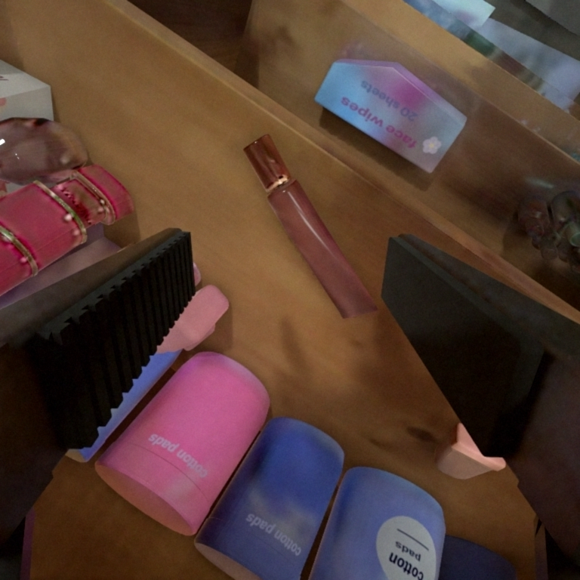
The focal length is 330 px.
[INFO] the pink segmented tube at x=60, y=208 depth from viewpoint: 205 mm
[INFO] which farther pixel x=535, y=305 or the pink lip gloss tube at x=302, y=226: the pink lip gloss tube at x=302, y=226
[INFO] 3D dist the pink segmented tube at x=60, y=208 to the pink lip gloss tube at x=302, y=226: 151 mm
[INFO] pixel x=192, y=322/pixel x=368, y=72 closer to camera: pixel x=192, y=322
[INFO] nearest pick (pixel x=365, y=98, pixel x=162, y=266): pixel x=162, y=266
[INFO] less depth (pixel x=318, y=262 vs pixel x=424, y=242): pixel x=424, y=242
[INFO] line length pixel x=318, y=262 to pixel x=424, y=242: 102 mm
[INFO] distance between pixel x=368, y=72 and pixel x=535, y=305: 449 mm
